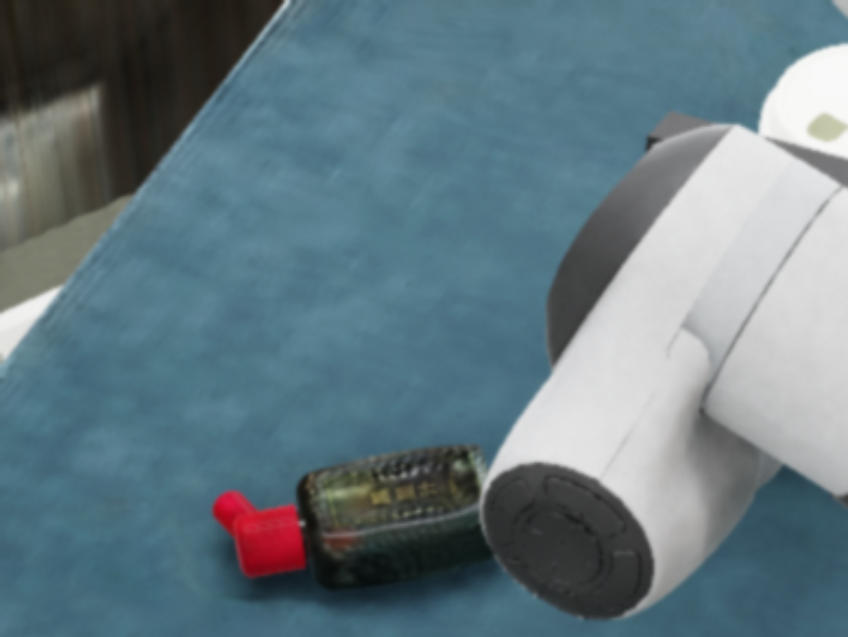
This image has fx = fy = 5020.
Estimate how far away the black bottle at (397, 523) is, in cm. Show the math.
Physical span ≈ 5.4 cm
Opposite edges: (385, 454), (409, 582)
Apparent span = √((409 - 385)² + (582 - 454)²) = 130 px
Depth = focal length · physical span / apparent span = 5020 · 5.4 / 130 = 208.5 cm
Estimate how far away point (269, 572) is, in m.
2.013
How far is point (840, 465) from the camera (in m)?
1.784
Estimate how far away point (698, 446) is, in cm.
181.7
